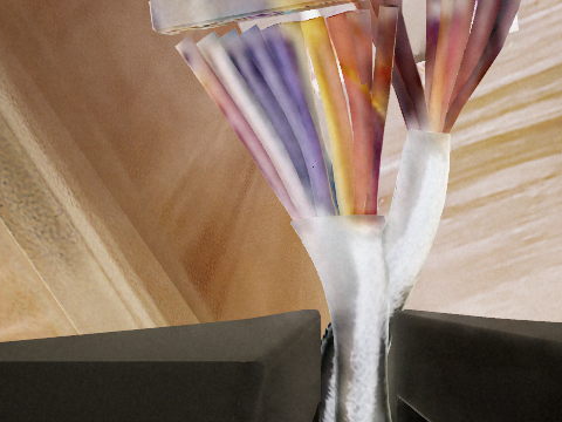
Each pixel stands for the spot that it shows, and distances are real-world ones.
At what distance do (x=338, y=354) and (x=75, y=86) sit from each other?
109mm

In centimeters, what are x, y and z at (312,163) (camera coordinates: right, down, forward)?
(0.3, -0.5, 8.9)

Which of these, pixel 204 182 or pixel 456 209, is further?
pixel 456 209

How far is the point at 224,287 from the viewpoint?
0.218 metres

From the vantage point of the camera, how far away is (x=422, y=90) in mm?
86

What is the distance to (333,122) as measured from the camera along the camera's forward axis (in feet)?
0.281

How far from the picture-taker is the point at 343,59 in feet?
0.270

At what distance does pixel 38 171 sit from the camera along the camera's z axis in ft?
0.486

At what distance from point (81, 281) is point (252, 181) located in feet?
0.404

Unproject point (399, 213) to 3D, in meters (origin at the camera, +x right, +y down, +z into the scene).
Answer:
(0.013, 0.000, 0.087)

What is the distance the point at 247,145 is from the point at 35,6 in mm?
103

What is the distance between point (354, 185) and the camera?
89 mm

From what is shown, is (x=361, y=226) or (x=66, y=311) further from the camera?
(x=66, y=311)

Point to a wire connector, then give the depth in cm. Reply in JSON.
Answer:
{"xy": [287, 116], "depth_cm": 8.7}

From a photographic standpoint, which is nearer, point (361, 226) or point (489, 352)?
point (489, 352)

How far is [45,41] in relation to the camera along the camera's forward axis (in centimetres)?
17.2

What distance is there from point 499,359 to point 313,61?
0.042 metres

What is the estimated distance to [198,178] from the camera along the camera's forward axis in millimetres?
228
